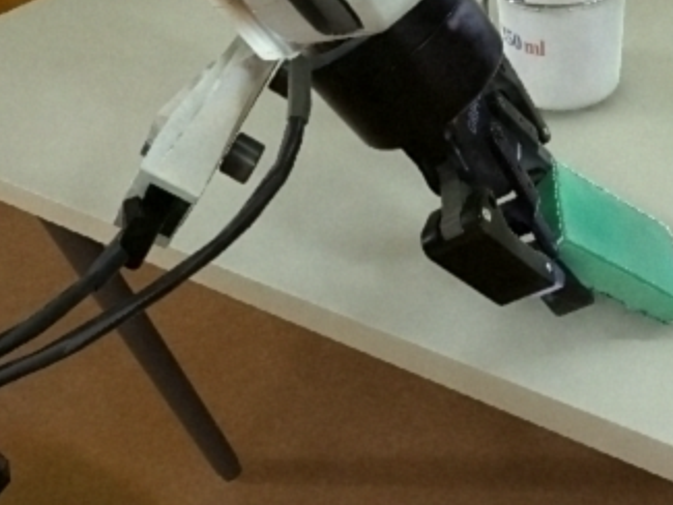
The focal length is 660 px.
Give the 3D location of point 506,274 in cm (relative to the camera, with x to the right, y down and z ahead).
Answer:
(6.8, 0.9, 25.7)

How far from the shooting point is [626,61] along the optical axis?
0.481m

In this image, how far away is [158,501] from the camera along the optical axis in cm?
123.4

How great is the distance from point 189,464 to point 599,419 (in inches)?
42.28

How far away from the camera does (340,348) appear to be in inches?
53.22

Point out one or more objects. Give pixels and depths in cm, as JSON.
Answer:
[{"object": "green sponge", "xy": [634, 247], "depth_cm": 30.5}]

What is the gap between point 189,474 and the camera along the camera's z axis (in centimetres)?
125.3

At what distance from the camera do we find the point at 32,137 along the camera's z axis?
588 millimetres

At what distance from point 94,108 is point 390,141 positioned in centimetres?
41.7

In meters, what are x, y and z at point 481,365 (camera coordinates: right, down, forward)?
(0.073, 0.055, 0.324)

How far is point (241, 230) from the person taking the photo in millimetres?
205

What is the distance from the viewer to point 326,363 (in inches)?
52.64

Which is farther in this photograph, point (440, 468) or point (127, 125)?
point (440, 468)

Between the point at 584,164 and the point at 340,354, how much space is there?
3.207ft

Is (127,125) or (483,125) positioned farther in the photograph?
(127,125)

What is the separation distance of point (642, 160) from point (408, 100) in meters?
0.233

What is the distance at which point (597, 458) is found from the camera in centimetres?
104.6
